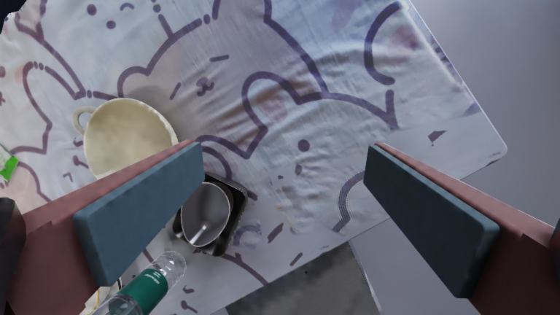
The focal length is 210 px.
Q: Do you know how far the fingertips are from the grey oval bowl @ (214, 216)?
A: About 326 millimeters
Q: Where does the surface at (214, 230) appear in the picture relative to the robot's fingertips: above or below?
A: Below
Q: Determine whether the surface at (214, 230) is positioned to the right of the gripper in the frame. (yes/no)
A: No
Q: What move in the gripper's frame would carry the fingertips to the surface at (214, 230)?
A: 128 millimeters to the left, 214 millimeters down, 206 millimeters forward
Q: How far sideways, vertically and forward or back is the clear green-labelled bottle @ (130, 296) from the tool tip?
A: 231 millimeters to the left, 265 millimeters down, 117 millimeters forward
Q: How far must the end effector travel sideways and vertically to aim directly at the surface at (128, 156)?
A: 297 millimeters to the left, 91 millimeters down
